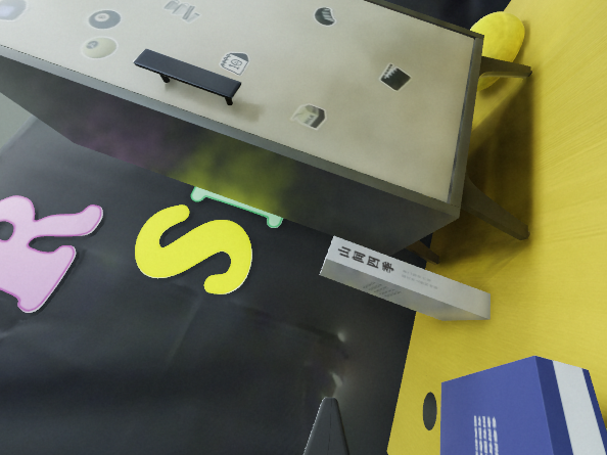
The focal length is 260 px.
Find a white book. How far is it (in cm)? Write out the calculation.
Position in the image: (383, 275)
Edge pixels: (326, 255), (490, 316)
Apparent size = √((490 − 326)² + (316 − 255)²) = 175 px
True size ≈ 26.0 cm
Depth = focal length × true size / apparent size = 260 × 26.0 / 175 = 38.6 cm
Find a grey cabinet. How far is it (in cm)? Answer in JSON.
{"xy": [276, 136], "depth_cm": 35.7}
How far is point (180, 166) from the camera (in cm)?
52.4
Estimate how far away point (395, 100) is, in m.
0.409
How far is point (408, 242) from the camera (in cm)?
49.0
